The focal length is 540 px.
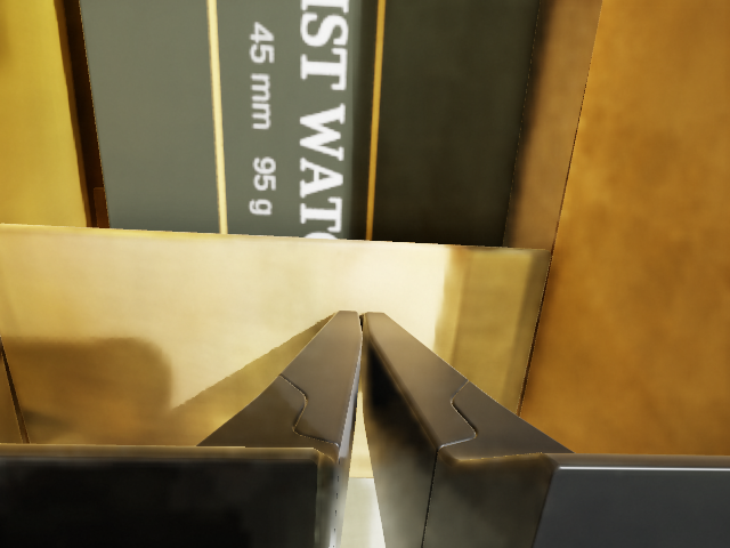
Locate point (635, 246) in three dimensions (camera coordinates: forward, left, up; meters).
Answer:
(0.087, -0.044, 0.005)

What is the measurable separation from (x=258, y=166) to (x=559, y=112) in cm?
6.6

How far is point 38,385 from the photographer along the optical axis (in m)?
0.115

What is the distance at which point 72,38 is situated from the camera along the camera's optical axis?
13.4cm

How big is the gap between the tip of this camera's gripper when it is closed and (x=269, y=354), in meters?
0.019

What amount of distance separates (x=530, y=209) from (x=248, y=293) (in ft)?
0.211

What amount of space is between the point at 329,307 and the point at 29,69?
85 mm

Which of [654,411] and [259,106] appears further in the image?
[259,106]

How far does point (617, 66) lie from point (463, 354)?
0.061 meters

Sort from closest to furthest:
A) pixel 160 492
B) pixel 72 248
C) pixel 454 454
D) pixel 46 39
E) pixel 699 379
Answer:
1. pixel 160 492
2. pixel 454 454
3. pixel 699 379
4. pixel 72 248
5. pixel 46 39

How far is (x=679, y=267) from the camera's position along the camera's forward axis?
0.080 m

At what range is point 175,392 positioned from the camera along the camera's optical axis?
0.117m

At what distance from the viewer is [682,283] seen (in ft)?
0.261

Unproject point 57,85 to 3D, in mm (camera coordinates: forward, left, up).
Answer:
(130, 75, 46)

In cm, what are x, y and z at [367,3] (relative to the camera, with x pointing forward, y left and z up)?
(11.2, -0.1, 5.6)

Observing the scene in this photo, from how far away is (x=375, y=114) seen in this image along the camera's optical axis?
0.121m

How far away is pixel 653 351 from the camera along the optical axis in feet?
0.280

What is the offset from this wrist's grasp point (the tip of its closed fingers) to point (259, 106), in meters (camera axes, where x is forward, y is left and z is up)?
(0.008, 0.022, 0.050)

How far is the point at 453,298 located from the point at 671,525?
70 mm

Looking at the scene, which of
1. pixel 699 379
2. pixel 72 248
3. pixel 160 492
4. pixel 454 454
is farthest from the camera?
pixel 72 248

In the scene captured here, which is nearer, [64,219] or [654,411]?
[654,411]

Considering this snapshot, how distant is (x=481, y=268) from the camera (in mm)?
105

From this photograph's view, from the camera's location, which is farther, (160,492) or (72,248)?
(72,248)

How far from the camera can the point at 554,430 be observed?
11.0cm

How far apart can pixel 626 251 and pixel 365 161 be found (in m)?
0.060

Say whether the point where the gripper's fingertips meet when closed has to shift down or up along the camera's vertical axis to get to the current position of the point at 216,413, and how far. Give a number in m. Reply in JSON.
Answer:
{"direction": "down", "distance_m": 0.018}

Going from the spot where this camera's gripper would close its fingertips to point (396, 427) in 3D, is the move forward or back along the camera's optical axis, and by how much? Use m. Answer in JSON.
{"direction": "back", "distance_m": 0.034}
